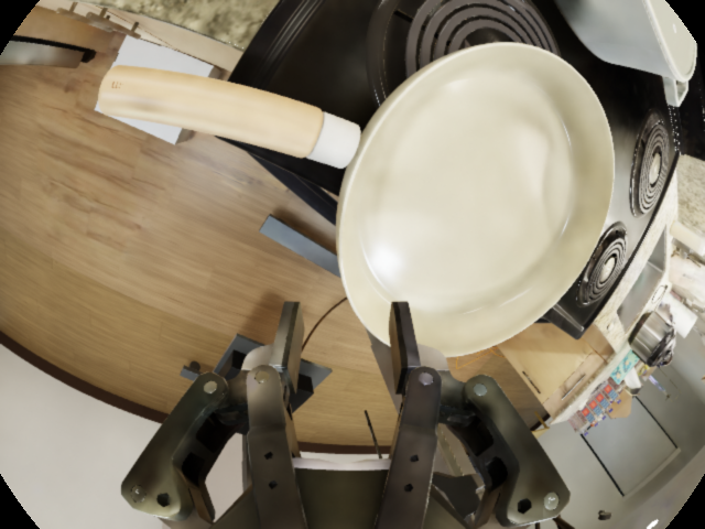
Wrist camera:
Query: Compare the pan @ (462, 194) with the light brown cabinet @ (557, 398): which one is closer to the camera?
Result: That's the pan.
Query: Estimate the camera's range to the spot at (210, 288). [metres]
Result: About 1.21 metres.
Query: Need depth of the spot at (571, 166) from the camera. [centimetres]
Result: About 22 centimetres from the camera.
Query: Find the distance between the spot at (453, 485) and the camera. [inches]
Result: 13 inches.
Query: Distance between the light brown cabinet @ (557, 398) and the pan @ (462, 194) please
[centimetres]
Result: Close to 175 centimetres.
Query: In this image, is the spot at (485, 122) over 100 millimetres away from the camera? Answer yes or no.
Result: Yes.
